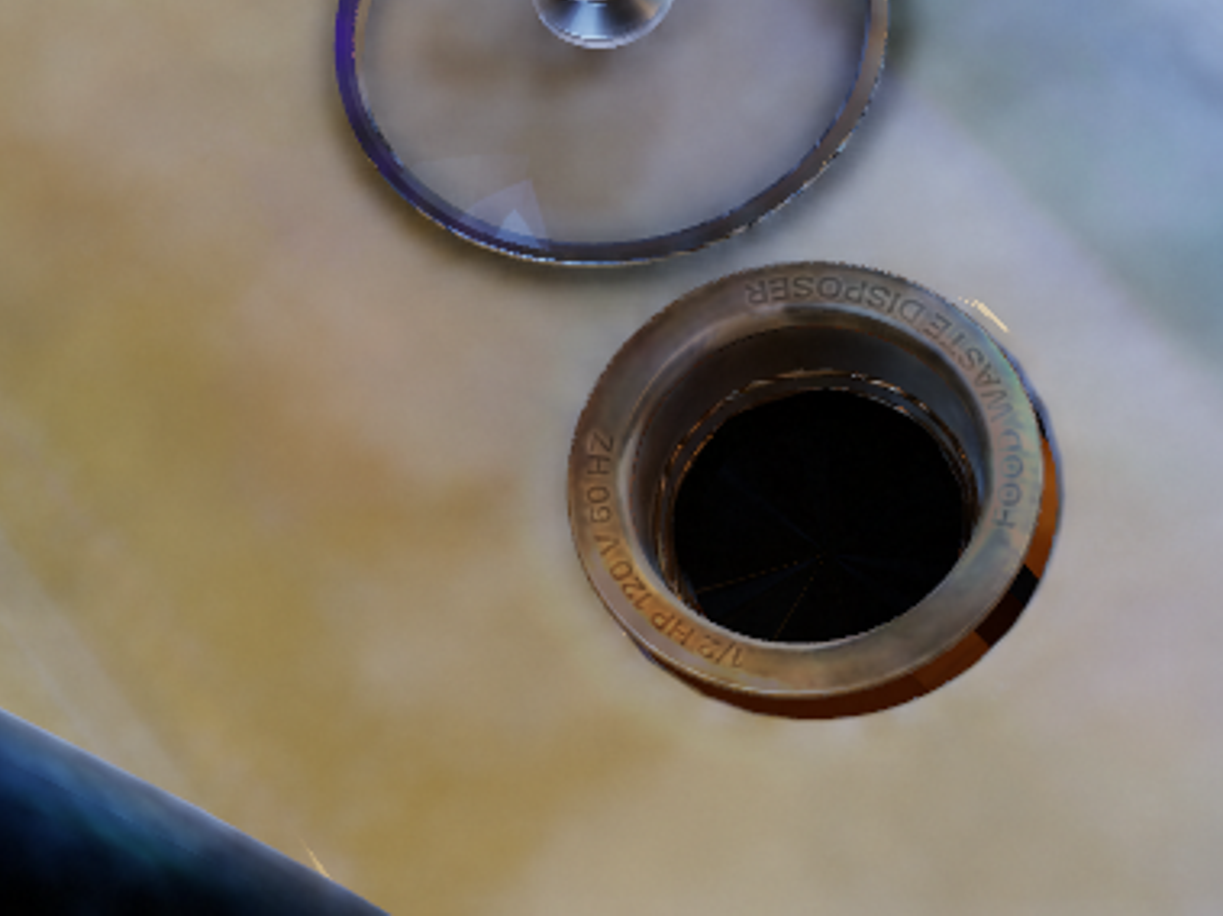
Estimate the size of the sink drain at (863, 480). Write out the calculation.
Physical size ≈ 11.5 cm
Edge pixels: (568, 480), (1045, 480)
Apparent size = 1045 − 568 = 477 px
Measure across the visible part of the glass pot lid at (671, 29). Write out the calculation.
Physical size ≈ 14.6 cm
Edge pixels: (336, 29), (890, 29)
Apparent size = 890 − 336 = 554 px
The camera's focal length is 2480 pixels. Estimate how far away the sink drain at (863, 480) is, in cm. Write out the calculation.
Depth = focal length × physical size ÷ apparent size = 2480 × 11.5 ÷ 477 = 59.8 cm
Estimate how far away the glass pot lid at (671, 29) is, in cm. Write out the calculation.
Depth = focal length × physical size ÷ apparent size = 2480 × 14.6 ÷ 554 = 65.4 cm
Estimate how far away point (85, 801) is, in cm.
6.9
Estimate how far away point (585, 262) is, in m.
0.621
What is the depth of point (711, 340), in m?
0.620
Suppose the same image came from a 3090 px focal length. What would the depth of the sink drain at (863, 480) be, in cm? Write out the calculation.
Depth = focal length × physical size ÷ apparent size = 3090 × 11.5 ÷ 477 = 74.5 cm
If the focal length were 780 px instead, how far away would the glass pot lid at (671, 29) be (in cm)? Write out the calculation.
Depth = focal length × physical size ÷ apparent size = 780 × 14.6 ÷ 554 = 20.6 cm
